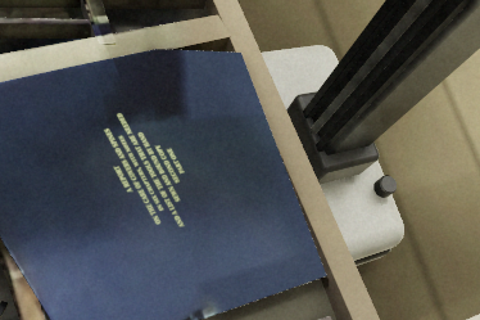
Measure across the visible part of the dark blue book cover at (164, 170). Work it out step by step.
Actual size: about 25.0 cm
Endpoints: (2, 240), (269, 126)
Size in pixels = sqrt((269 - 2)^2 + (240 - 126)^2) = 290 px
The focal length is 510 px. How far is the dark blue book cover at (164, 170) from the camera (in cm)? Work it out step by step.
Depth = focal length * actual size / size in pixels = 510 * 25.0 / 290 = 44.0 cm
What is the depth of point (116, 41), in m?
0.45
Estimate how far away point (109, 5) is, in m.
0.49
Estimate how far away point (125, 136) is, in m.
0.42
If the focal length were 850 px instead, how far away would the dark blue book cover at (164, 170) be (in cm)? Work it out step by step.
Depth = focal length * actual size / size in pixels = 850 * 25.0 / 290 = 73.3 cm
